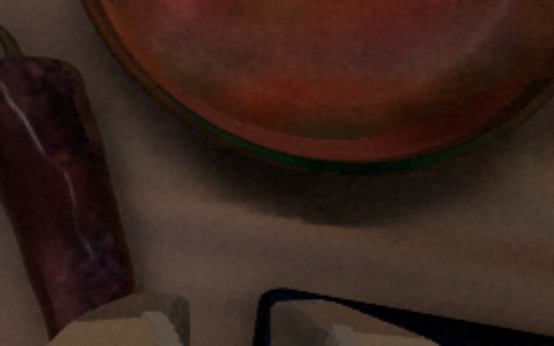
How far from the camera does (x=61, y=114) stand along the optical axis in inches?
10.83

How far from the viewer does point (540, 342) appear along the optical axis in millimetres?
300

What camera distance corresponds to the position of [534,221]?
13.30 inches

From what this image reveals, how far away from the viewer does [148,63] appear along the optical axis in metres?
0.29

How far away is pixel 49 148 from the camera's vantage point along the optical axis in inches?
10.55

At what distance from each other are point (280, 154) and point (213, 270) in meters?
0.06

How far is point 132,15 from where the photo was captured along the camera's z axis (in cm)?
30.2

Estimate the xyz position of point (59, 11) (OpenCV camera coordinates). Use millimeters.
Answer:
(-90, -67, 318)

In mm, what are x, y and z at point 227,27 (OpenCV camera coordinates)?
(-20, -59, 320)

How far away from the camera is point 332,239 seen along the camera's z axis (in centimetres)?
32.1

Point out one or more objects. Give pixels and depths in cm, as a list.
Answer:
- dark red pepper (35, 185): 26.6 cm

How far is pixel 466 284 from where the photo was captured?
1.074ft
